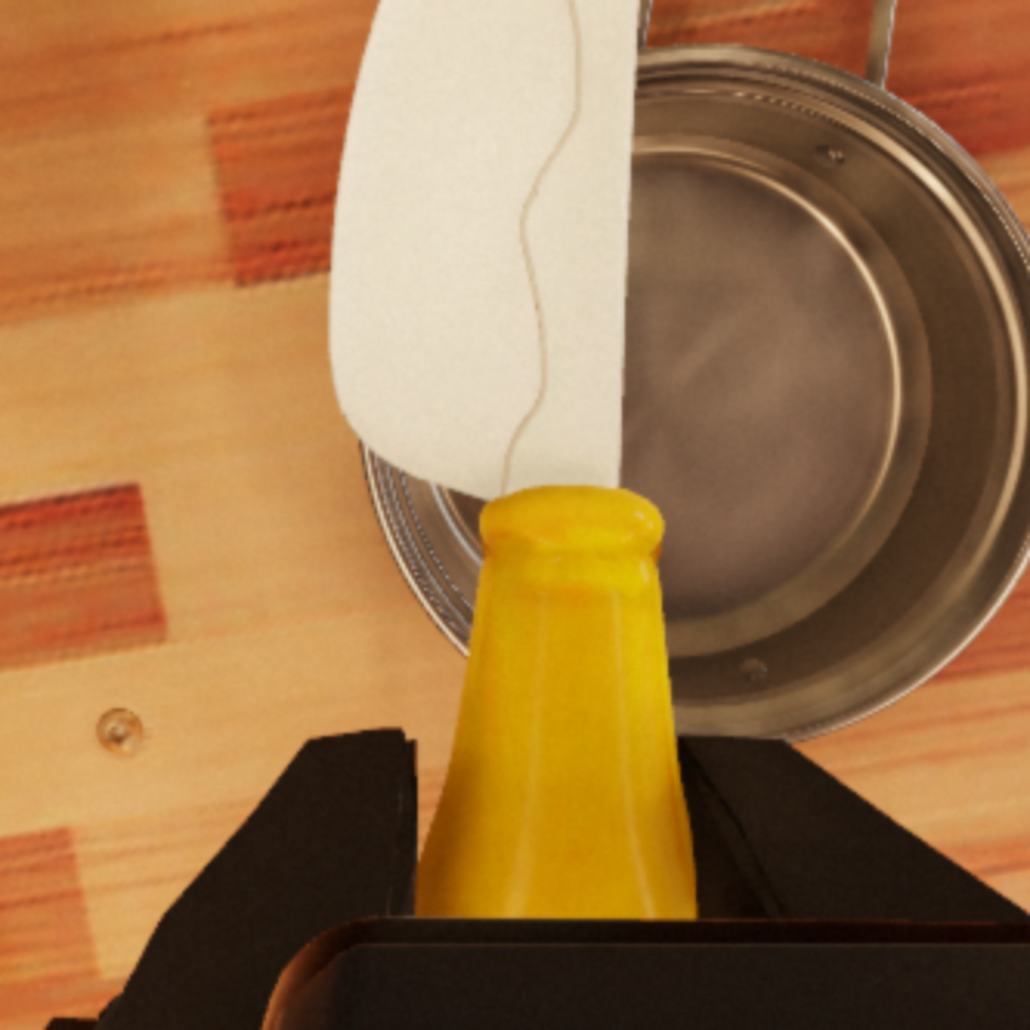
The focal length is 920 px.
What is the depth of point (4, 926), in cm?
16.8
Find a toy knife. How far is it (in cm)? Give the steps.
Pixel: (515, 171)
Opposite edges: (331, 274), (627, 264)
Span in pixels = sqrt((627 - 331)^2 + (274 - 264)^2) = 296 px
Physical span ≈ 2.5 cm
Depth = focal length * physical span / span in pixels = 920 * 2.5 / 296 = 7.8 cm
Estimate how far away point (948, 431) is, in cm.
14.5
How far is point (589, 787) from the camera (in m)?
0.075
